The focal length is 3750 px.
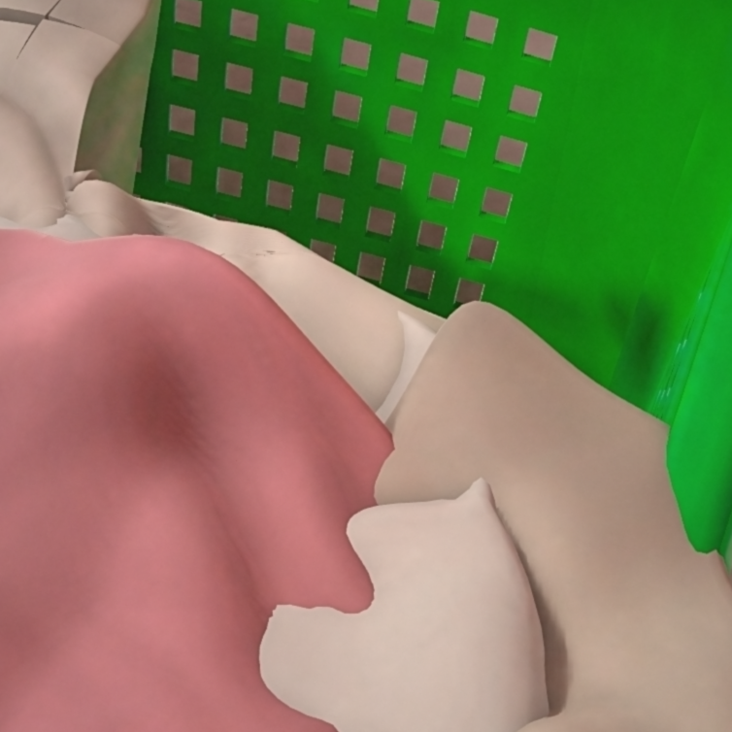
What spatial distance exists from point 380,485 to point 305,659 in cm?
3.8

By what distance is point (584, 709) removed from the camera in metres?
0.53

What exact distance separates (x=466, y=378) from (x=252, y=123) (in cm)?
13.7

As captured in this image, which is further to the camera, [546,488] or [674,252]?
[674,252]

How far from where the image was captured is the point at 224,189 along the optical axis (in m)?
0.73

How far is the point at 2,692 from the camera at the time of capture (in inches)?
19.99

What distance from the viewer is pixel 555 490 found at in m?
0.55

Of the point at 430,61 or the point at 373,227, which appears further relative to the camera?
the point at 373,227

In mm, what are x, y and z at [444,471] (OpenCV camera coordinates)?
(12, 16, 554)

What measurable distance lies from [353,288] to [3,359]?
0.08 m

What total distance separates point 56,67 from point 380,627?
130 mm

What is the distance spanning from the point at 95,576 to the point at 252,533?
0.03 meters

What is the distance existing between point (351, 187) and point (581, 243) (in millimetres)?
44

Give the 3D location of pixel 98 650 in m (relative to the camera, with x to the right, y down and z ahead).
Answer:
(-0.037, 0.039, 0.514)

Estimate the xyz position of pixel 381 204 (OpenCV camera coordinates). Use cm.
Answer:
(0.3, -3.0, 68.7)

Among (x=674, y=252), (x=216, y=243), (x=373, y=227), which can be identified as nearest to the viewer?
(x=216, y=243)

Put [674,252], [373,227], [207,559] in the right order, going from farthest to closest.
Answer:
[373,227], [674,252], [207,559]

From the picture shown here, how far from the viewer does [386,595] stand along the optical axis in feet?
1.75

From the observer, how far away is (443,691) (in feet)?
1.70

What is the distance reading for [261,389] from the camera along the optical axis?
1.783 ft

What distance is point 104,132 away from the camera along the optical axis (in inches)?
25.36

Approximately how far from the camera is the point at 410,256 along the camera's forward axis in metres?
0.69

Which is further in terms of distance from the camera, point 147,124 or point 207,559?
point 147,124
